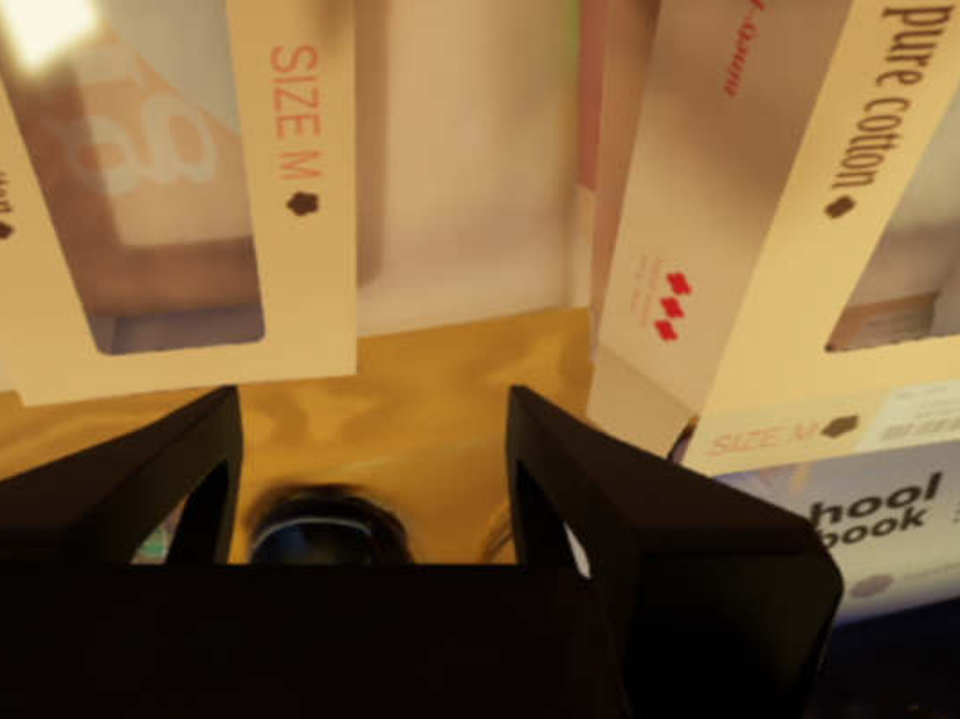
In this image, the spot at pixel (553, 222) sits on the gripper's right.
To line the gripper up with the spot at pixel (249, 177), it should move 3 cm left and 2 cm up.
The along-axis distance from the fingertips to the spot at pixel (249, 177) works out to 6 cm.
